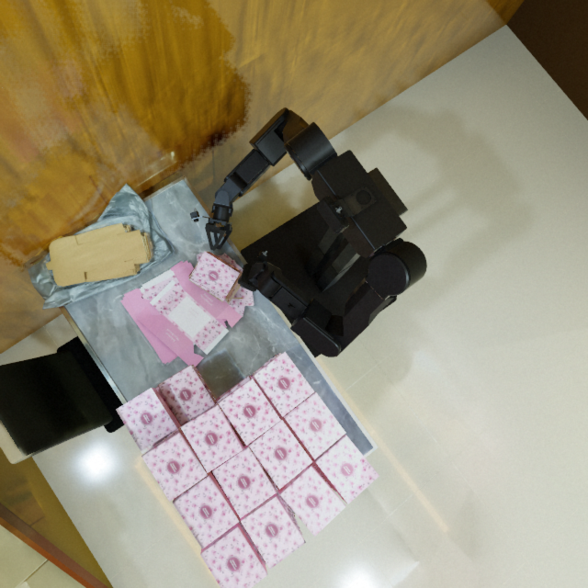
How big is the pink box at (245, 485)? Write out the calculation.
Actual size ~ 14.6 cm
Edge pixels: (229, 458), (258, 505)
Apparent size = sqrt((258 - 229)**2 + (505 - 458)**2) = 55 px
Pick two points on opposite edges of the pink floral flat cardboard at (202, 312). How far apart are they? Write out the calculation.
Actual size ~ 27.0 cm
Edge pixels: (170, 282), (225, 334)
Apparent size = sqrt((225 - 170)**2 + (334 - 282)**2) = 76 px
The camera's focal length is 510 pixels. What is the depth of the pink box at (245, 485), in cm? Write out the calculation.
Depth = focal length * actual size / apparent size = 510 * 14.6 / 55 = 135.4 cm
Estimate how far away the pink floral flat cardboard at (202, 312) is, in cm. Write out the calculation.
Depth = focal length * actual size / apparent size = 510 * 27.0 / 76 = 181.2 cm
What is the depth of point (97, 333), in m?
1.74
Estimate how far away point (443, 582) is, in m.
2.42
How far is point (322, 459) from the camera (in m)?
1.41
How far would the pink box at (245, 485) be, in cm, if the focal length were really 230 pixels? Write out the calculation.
Depth = focal length * actual size / apparent size = 230 * 14.6 / 55 = 61.1 cm
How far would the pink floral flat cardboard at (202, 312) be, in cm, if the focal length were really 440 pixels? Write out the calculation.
Depth = focal length * actual size / apparent size = 440 * 27.0 / 76 = 156.3 cm
